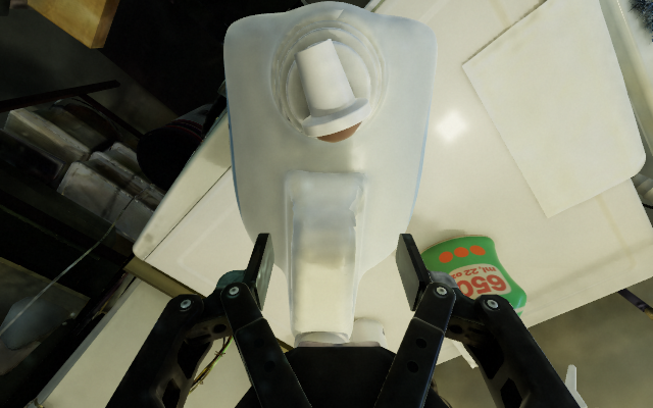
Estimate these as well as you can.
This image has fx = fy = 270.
How much distance lies between the spot at pixel [16, 304] and the large white detergent jug at [310, 158], point to point?
911 mm.

Pick the farther one: the large white detergent jug at [310, 158] or the spot at pixel [407, 363].
The large white detergent jug at [310, 158].

From where the camera stands, is the spot at pixel [483, 290] or the spot at pixel [413, 284] closer?
The spot at pixel [413, 284].

The spot at pixel [0, 377] and the spot at pixel [482, 138]: which one is nearer to the camera?
The spot at pixel [482, 138].

